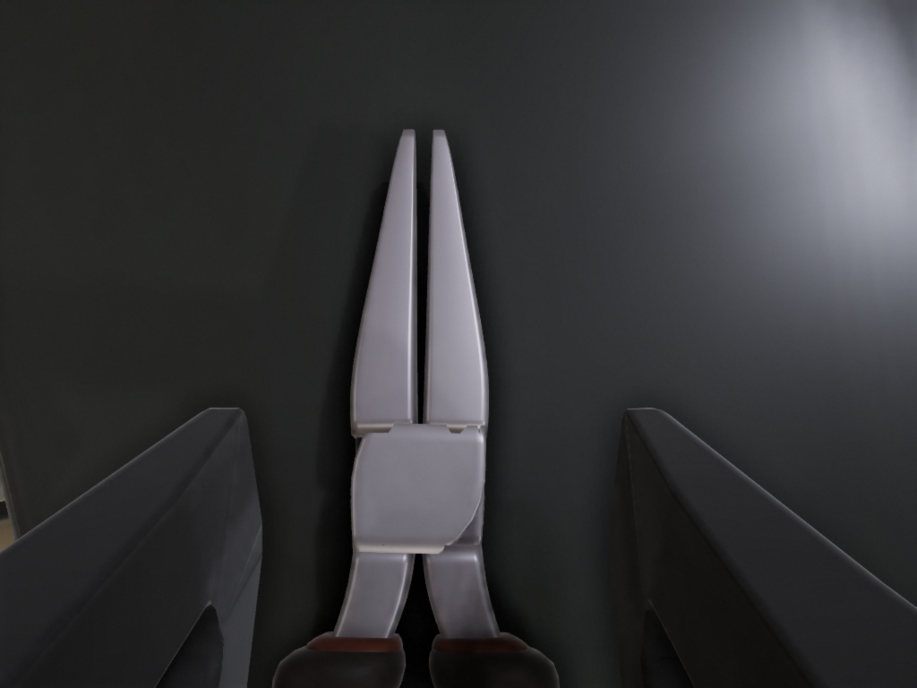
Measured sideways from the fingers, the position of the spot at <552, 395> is 1 centimetre right.
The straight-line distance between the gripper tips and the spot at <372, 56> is 5 centimetres.
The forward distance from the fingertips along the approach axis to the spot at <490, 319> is 3 centimetres.
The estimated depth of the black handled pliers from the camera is 9 centimetres.
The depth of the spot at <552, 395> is 11 centimetres.
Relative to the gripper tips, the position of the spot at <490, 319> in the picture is higher.
